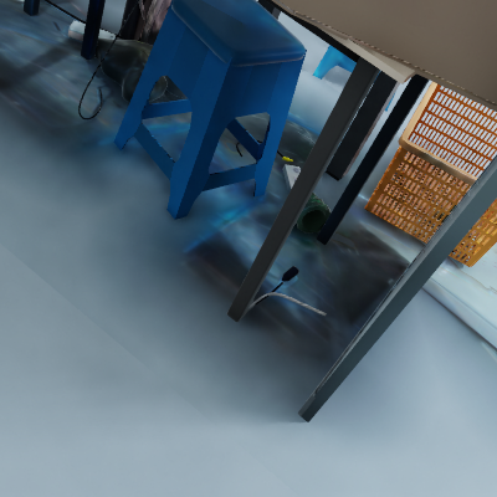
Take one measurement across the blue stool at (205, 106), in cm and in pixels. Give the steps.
True span ≈ 38.9 cm
Opposite edges: (136, 86), (283, 130)
Apparent span = √((283 - 136)² + (130 - 86)²) = 153 px
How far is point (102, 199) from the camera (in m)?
1.57
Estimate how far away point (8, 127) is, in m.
1.63
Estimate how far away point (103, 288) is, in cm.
138.6
